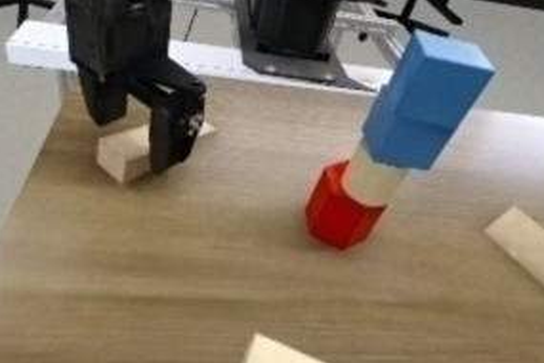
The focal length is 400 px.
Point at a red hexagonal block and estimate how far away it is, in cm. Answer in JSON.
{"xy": [344, 228], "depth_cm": 23.6}
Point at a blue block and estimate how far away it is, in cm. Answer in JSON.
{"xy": [441, 98], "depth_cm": 17.2}
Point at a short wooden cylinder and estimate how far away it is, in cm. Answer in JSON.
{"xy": [380, 184], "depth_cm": 21.1}
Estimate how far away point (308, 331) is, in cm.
20.6
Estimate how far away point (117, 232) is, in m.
0.232
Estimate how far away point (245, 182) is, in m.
0.281
